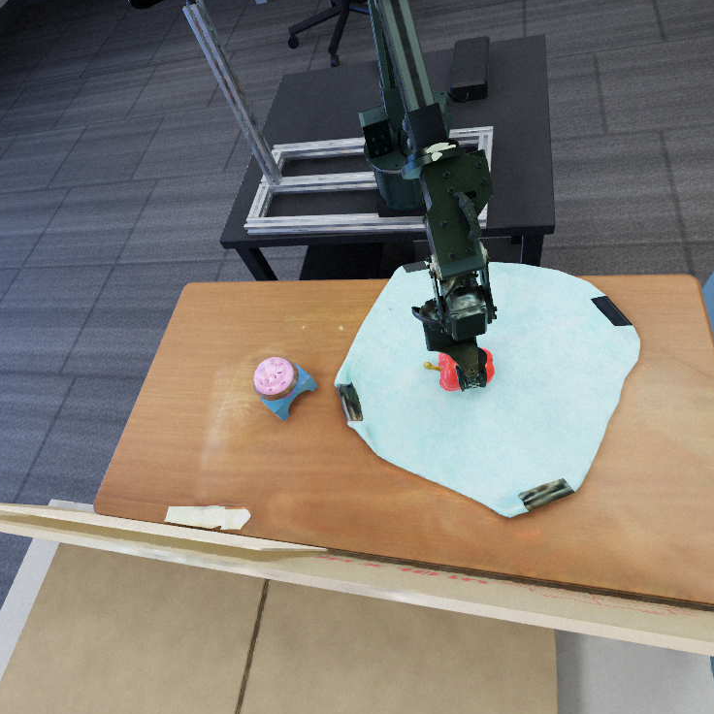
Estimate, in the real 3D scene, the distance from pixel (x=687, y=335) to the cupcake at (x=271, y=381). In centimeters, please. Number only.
44.7
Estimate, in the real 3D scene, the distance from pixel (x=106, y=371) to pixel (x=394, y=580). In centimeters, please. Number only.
157.2
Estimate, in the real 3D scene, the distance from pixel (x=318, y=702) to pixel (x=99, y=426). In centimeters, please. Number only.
137.3
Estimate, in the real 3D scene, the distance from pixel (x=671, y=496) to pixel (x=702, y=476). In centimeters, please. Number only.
3.4
